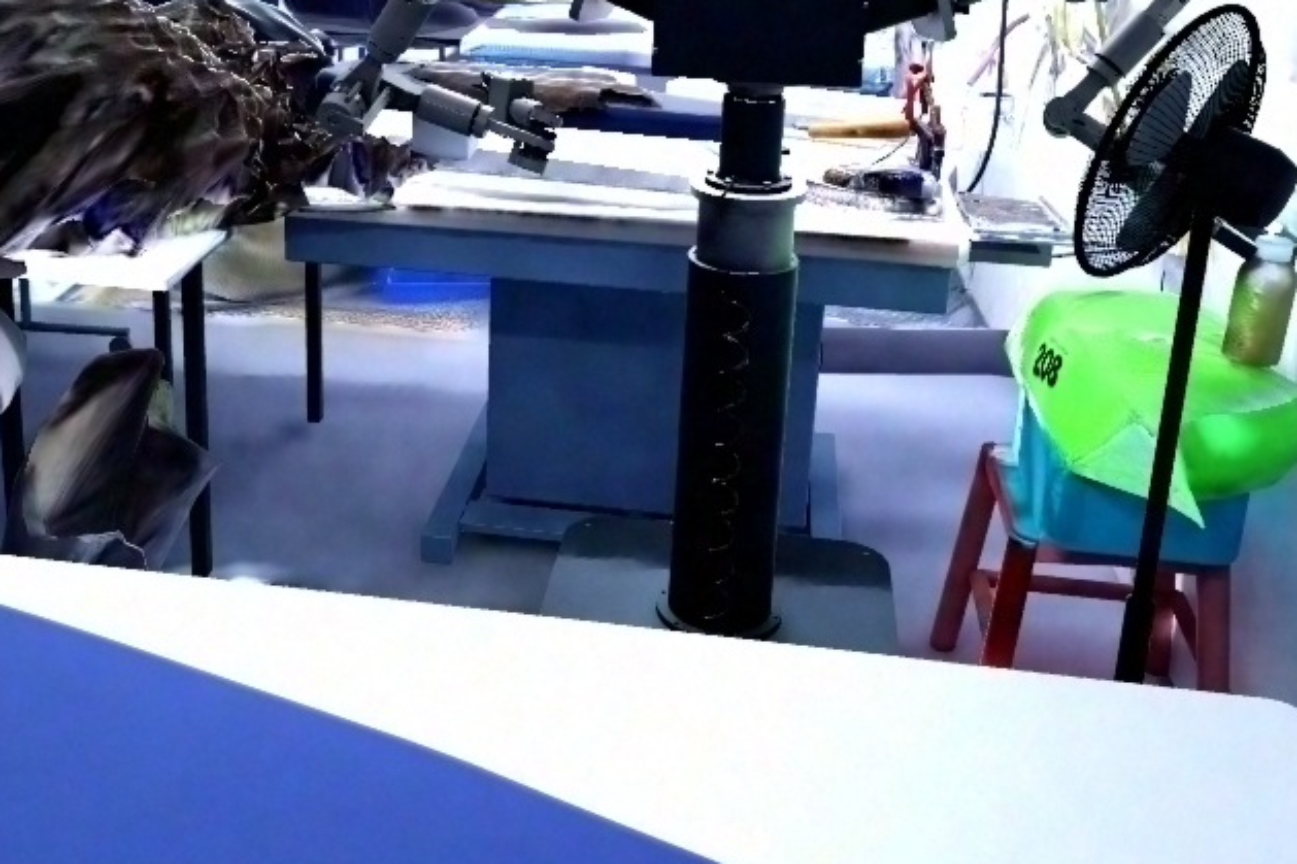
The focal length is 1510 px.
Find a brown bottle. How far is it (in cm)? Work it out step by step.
Pixel: (1265, 289)
Edge pixels: (1247, 364), (1277, 235)
Size in pixels = sqrt((1277 - 1247)^2 + (364 - 235)^2) = 132 px
True size ≈ 18.5 cm
Distance = focal length * true size / size in pixels = 1510 * 18.5 / 132 = 211.6 cm
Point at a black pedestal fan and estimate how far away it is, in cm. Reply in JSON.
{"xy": [1215, 161], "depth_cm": 179.5}
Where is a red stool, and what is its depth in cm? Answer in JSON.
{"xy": [1013, 572], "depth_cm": 221.2}
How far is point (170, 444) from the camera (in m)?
2.572
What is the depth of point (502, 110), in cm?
241.6
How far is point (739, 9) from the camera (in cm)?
194.8
